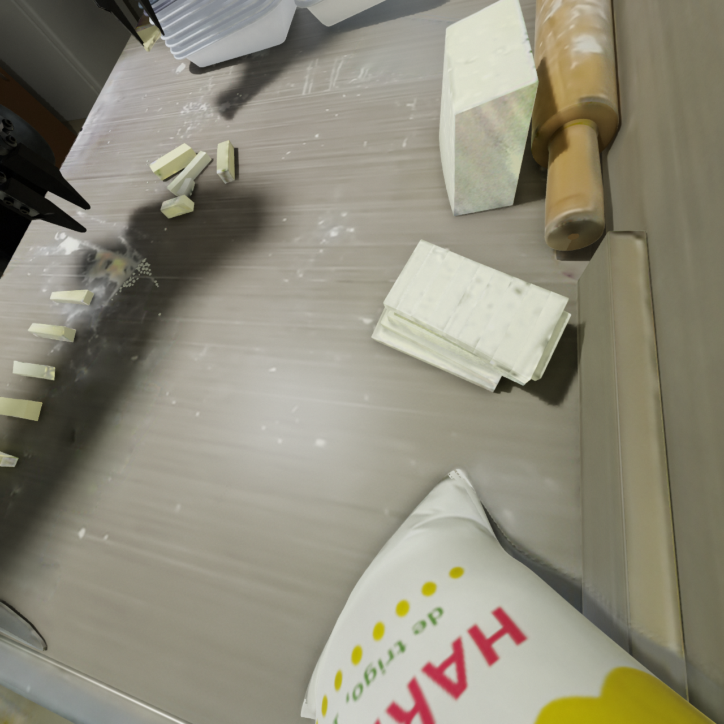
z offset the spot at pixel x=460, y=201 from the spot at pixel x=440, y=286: 49 millimetres
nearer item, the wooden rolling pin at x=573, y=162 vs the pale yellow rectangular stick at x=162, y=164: the wooden rolling pin
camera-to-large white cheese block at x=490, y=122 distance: 195 millimetres
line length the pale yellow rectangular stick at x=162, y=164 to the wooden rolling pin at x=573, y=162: 383 millimetres
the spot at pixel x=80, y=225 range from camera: 302 millimetres
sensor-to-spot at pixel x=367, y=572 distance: 168 millimetres
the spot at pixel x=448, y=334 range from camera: 189 millimetres
